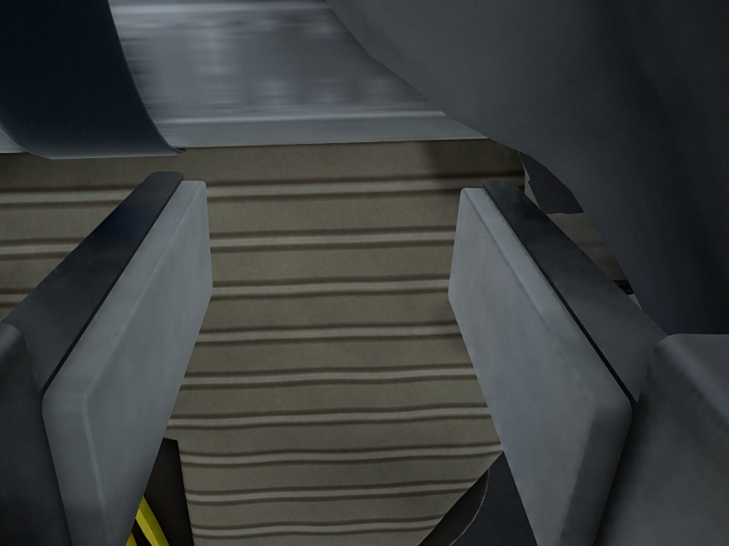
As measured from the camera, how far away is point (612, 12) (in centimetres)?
8.2

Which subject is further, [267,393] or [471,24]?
[267,393]

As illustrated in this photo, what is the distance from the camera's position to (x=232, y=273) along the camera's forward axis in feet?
0.957

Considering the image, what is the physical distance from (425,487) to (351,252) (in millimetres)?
142

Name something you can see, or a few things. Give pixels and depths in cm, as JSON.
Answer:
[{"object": "yellow thread snips", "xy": [146, 527], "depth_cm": 33.9}]

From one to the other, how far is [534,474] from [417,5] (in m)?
0.060

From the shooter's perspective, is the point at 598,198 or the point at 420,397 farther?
the point at 420,397

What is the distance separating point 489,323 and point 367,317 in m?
0.233

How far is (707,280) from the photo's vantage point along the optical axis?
8.5 cm

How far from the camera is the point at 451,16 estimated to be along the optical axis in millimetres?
84

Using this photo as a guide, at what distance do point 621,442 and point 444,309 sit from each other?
259mm

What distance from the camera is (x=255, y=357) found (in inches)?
12.10

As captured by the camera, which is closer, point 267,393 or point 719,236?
point 719,236

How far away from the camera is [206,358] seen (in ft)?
1.005

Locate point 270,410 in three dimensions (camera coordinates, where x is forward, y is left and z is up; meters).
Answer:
(0.318, 0.048, -0.070)

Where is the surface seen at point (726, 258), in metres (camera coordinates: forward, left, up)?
(0.082, -0.047, 0.002)

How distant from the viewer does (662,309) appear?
90mm

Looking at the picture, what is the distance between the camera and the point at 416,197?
0.933 ft
